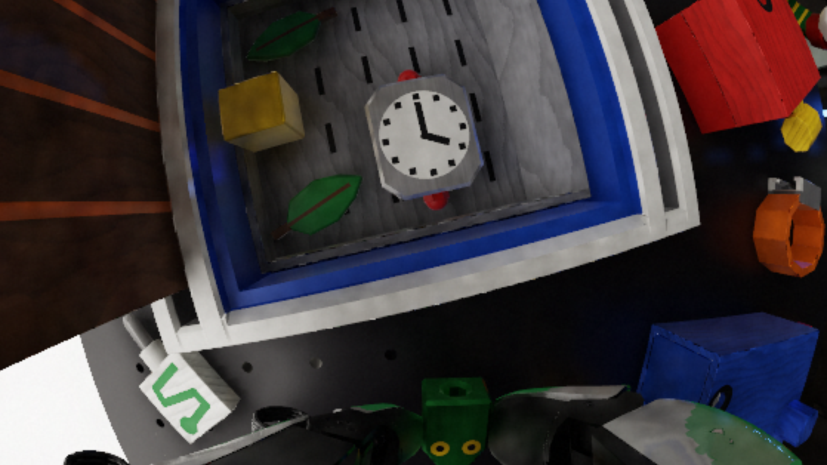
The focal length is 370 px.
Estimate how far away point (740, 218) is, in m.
0.145
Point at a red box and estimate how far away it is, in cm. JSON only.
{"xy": [730, 39], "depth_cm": 9.5}
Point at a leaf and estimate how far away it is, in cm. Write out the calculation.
Location: (323, 196)
Opposite edges: (306, 185), (327, 226)
Apparent size = sqrt((327 - 306)^2 + (226 - 185)^2) = 46 px
Real size: about 1.4 cm
Distance from the camera = focal length * real size / apparent size = 370 * 1.4 / 46 = 11.3 cm
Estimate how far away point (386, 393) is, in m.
0.137
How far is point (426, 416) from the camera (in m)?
0.101
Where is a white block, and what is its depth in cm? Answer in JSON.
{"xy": [198, 406], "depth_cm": 12.0}
